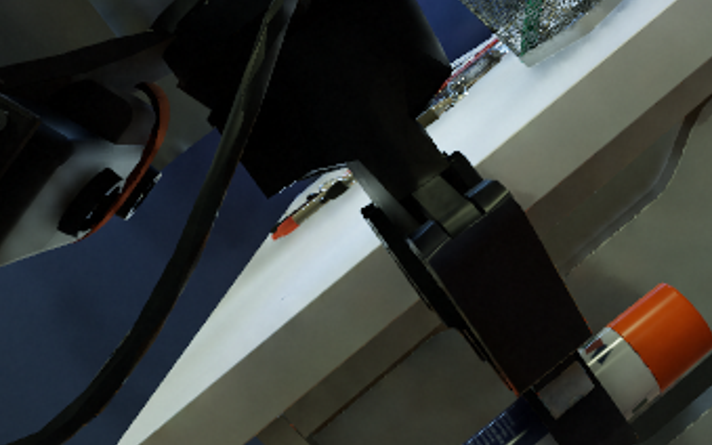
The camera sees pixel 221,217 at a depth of 117.2 cm.
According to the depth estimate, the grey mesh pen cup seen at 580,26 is 45.9 cm from the camera.
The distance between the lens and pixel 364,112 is 23.5 cm.
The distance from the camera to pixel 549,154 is 38.1 cm.
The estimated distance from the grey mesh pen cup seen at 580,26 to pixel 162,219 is 81.2 cm.
